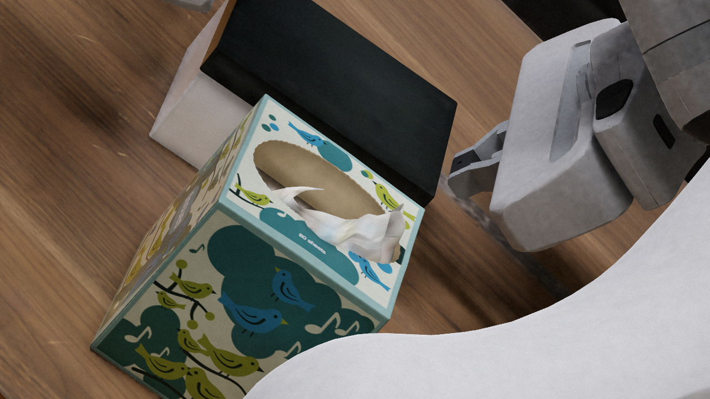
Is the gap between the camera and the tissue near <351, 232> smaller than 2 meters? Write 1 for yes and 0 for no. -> 1
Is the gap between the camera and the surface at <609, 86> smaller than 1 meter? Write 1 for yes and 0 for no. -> 0
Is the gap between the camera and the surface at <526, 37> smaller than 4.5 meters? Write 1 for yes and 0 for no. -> 1
